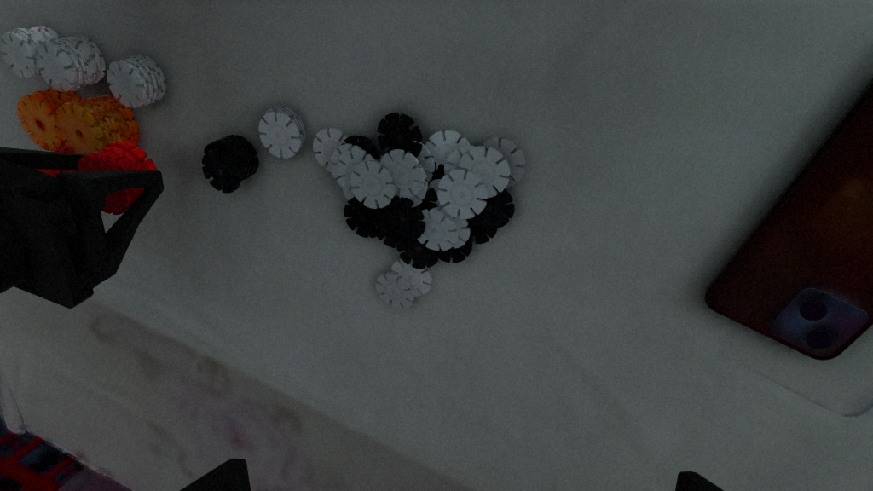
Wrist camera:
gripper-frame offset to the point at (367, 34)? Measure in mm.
56 to the left, 89 up, 259 forward
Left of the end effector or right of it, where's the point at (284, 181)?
left
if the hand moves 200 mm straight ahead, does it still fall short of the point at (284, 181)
yes
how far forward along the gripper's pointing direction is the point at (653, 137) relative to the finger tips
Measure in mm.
214
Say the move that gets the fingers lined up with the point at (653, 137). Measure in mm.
103 to the right, 36 up
